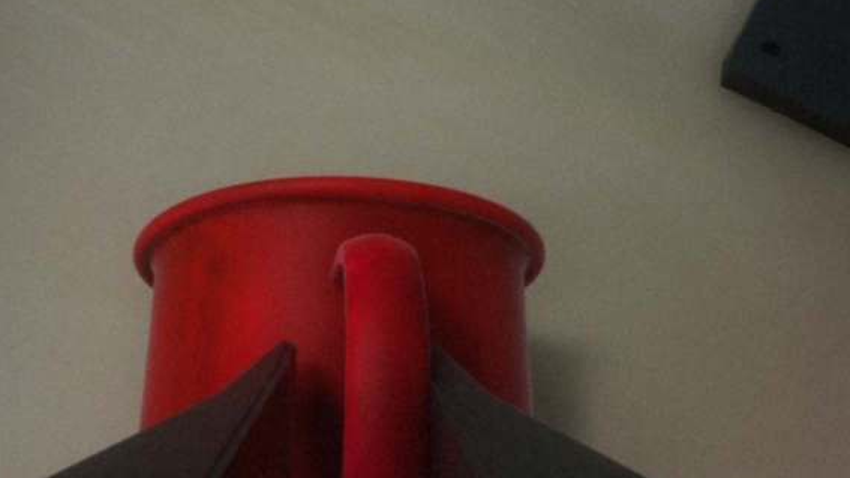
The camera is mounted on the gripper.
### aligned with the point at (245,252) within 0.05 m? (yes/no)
Yes

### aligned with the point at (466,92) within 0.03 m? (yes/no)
No

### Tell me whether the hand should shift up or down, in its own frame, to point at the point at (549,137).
up

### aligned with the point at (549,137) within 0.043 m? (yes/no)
No

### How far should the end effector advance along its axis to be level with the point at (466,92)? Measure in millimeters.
135

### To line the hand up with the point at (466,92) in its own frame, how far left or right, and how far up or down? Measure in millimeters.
right 32, then up 53

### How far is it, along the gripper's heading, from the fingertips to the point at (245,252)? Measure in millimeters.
17

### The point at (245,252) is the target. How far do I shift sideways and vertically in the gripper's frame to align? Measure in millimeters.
left 20, then up 18

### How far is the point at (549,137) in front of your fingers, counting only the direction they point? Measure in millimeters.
128

